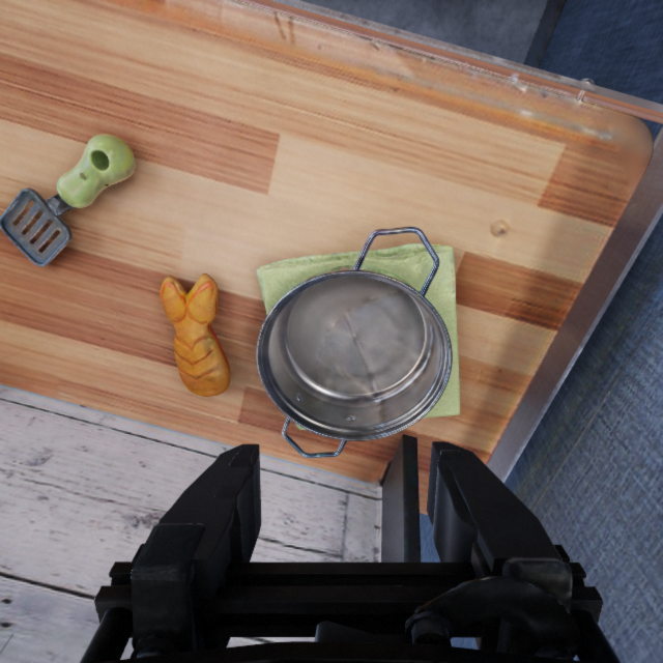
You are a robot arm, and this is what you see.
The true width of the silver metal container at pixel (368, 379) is 10.1 cm.
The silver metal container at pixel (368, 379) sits 29.0 cm from the camera.
